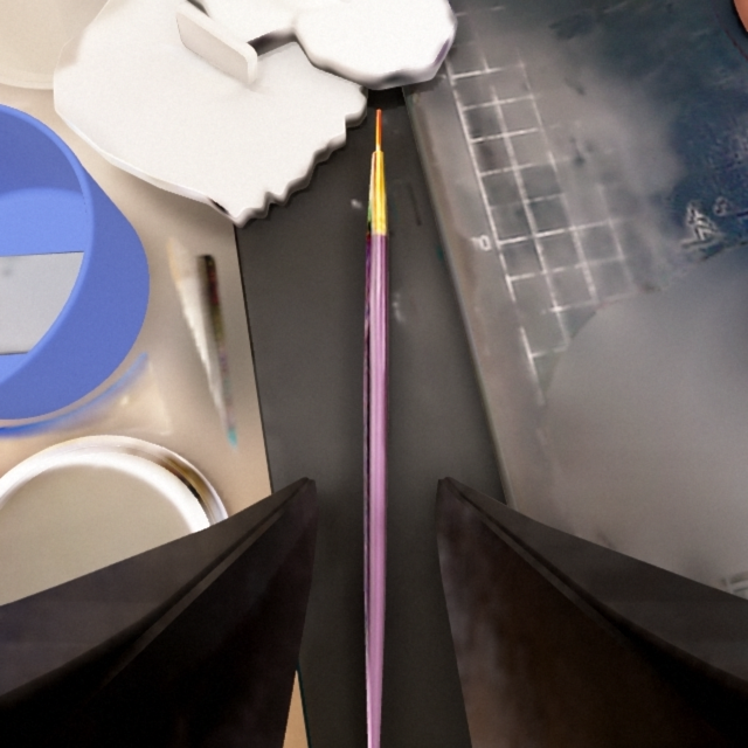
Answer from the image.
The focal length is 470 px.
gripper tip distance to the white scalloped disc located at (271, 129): 98 mm
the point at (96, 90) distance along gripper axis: 86 mm
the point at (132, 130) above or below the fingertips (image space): above
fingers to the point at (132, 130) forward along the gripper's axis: 77 mm
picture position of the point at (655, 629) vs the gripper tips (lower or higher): lower
